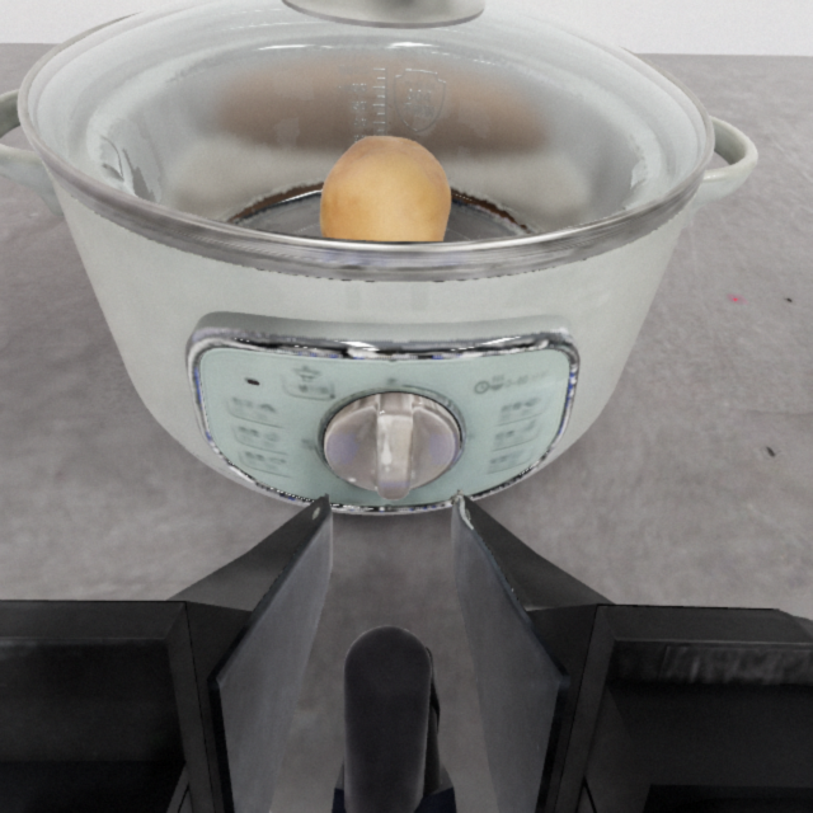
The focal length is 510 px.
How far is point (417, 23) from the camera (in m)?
0.152
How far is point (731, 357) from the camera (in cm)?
30.8
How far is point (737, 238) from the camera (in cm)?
39.8
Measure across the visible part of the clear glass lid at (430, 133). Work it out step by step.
Real size: about 20.5 cm
Opposite edges: (24, 133), (713, 133)
Size in the image = 713 - 24 = 689 px
